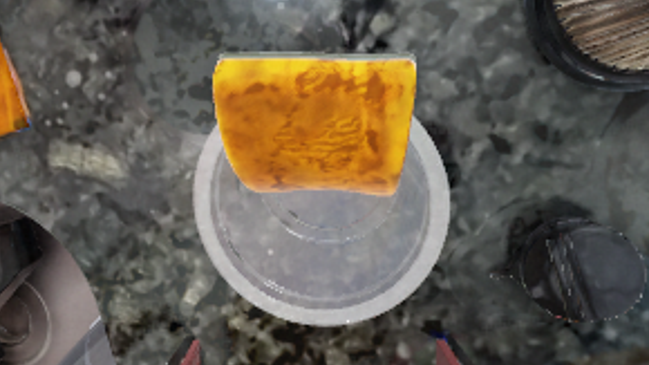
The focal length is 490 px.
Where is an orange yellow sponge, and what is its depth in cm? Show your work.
Position in the image: (289, 97)
Endpoints: (217, 120), (411, 124)
Span in pixels = √((411 − 217)² + (124 − 120)²) = 194 px
Real span ≈ 7.5 cm
Distance from the camera = focal length × real span ÷ span in pixels = 490 × 7.5 ÷ 194 = 18.9 cm
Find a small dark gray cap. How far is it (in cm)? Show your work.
Position in the image: (571, 272)
Endpoints: (548, 312), (603, 224)
Span in pixels = √((603 − 548)² + (312 − 224)²) = 104 px
Real span ≈ 5.1 cm
Distance from the camera = focal length × real span ÷ span in pixels = 490 × 5.1 ÷ 104 = 24.0 cm
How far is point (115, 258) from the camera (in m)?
0.286
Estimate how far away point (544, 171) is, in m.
0.246
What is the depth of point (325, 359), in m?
0.276
